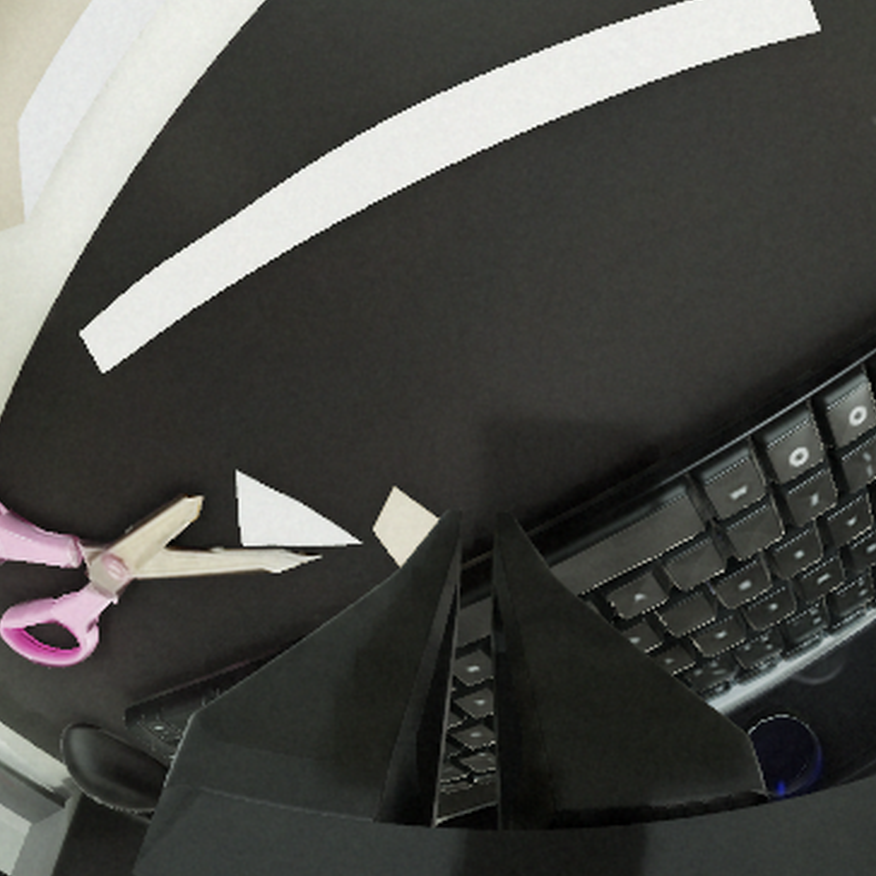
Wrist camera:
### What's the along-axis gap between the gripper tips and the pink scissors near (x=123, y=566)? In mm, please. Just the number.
22

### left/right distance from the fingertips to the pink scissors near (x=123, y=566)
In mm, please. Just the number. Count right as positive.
-120

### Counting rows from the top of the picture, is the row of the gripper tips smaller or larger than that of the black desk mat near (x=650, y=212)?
larger

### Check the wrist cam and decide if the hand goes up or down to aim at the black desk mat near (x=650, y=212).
up

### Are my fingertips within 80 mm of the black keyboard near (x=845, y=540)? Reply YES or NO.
NO

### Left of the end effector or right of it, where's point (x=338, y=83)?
left

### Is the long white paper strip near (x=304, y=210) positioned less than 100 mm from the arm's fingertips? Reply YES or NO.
YES

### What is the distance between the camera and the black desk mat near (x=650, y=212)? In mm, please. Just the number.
117

